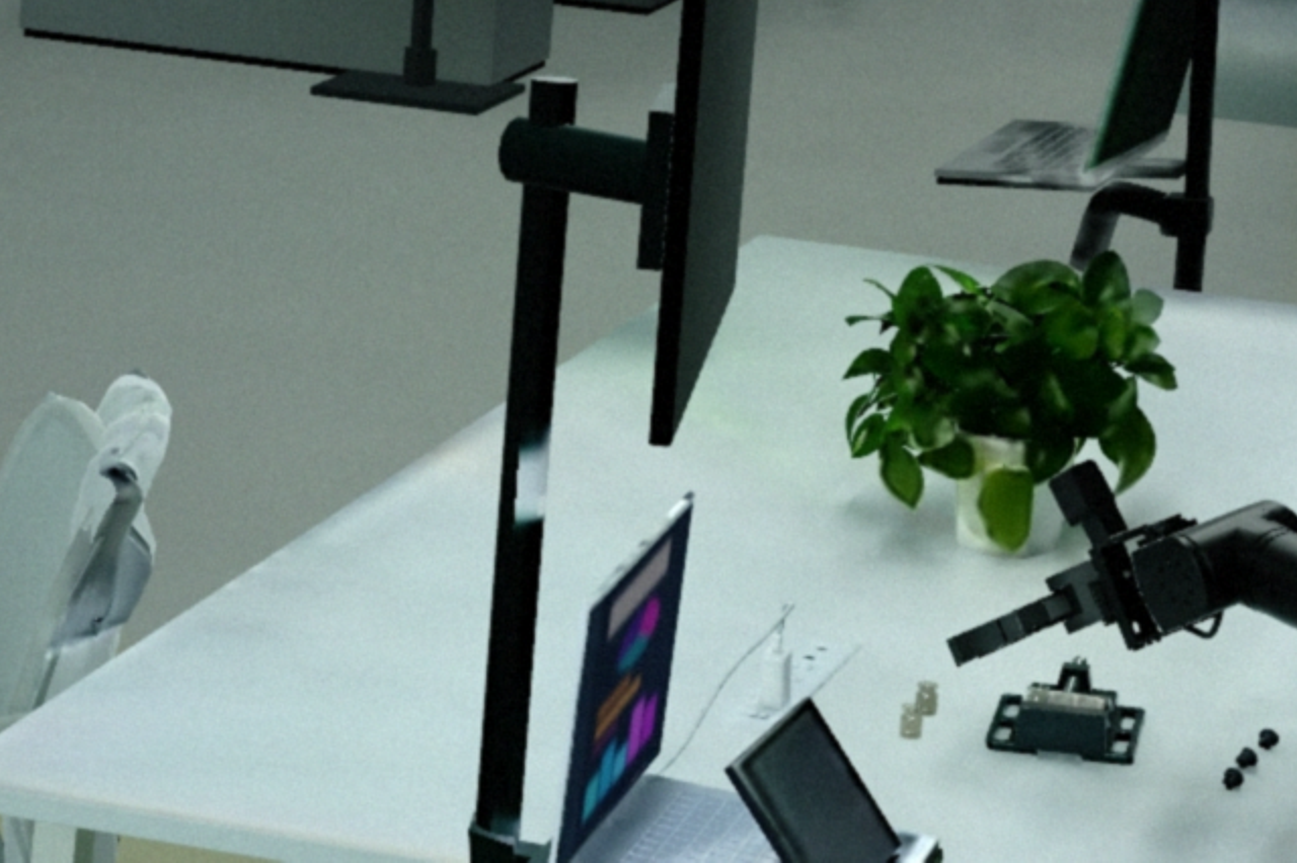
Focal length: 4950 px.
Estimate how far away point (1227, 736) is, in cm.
459.4
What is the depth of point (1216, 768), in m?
4.500
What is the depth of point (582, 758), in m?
3.720
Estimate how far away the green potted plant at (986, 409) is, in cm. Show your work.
True size ≈ 31.2 cm
Edges: (845, 421), (1138, 398)
Size in pixels = sqrt((1138 - 845)^2 + (421 - 398)^2) = 294 px
Distance from the camera = focal length * true size / size in pixels = 4950 * 31.2 / 294 = 525.3 cm
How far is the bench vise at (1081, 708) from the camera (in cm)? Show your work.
True size ≈ 13.7 cm
Edges: (999, 699), (1144, 716)
Size in pixels = sqrt((1144 - 999)^2 + (716 - 699)^2) = 146 px
Distance from the camera = focal length * true size / size in pixels = 4950 * 13.7 / 146 = 464.5 cm
